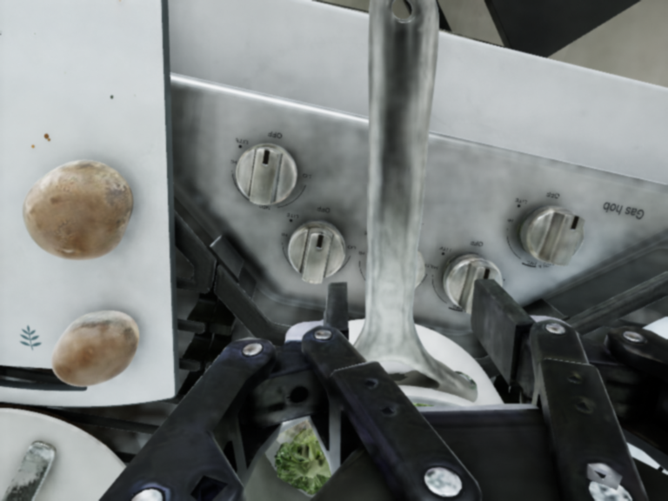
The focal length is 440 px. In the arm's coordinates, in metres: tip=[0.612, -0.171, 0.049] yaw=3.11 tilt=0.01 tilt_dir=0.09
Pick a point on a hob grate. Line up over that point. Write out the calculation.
Hob grate: at (187, 243)
Where the gripper would land: (396, 267)
Gap right in the image ~ -0.133 m
Gap up in the image ~ -0.023 m, after correcting for the viewing angle (in raw pixels, the point is above the landing spot)
Image right, in the arm's axes = (cos(yaw), sin(yaw)) = (cos(3.11), sin(3.11)) = (-1.000, 0.032)
Image up, in the arm's axes = (-sin(yaw), cos(yaw)) = (-0.032, -1.000)
Move = gap right * image right + gap up * image up = -0.133 * (-1.000, 0.032) + (-0.023) * (-0.032, -1.000) = (0.134, 0.019) m
New position = tip + move = (0.612, -0.171) + (0.134, 0.019) = (0.746, -0.152) m
Distance to move = sqrt(0.134**2 + 0.019**2) = 0.135 m
Lined up before moving (within 0.02 m)? 0.135 >= 0.02, so no
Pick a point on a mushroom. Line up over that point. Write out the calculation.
Mushroom: at (90, 339)
Where the gripper would land: (396, 267)
Gap right in the image ~ -0.187 m
Gap up in the image ~ -0.071 m
Image right, in the arm's axes = (cos(yaw), sin(yaw)) = (cos(3.11), sin(3.11)) = (-1.000, 0.032)
Image up, in the arm's axes = (-sin(yaw), cos(yaw)) = (-0.032, -1.000)
Move = gap right * image right + gap up * image up = -0.187 * (-1.000, 0.032) + (-0.071) * (-0.032, -1.000) = (0.189, 0.065) m
New position = tip + move = (0.612, -0.171) + (0.189, 0.065) = (0.801, -0.106) m
Distance to move = sqrt(0.189**2 + 0.065**2) = 0.200 m
Lined up before moving (within 0.02 m)? 0.200 >= 0.02, so no
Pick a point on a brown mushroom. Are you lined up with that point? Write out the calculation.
Brown mushroom: at (66, 204)
Where the gripper would land: (396, 267)
Gap right in the image ~ -0.178 m
Gap up in the image ~ 0.020 m
Image right, in the arm's axes = (cos(yaw), sin(yaw)) = (cos(3.11), sin(3.11)) = (-1.000, 0.032)
Image up, in the arm's axes = (-sin(yaw), cos(yaw)) = (-0.032, -1.000)
Move = gap right * image right + gap up * image up = -0.178 * (-1.000, 0.032) + 0.020 * (-0.032, -1.000) = (0.177, -0.026) m
New position = tip + move = (0.612, -0.171) + (0.177, -0.026) = (0.789, -0.197) m
Distance to move = sqrt(0.177**2 + (-0.026)**2) = 0.179 m
Lined up (within 0.02 m)? 0.179 >= 0.02, so no
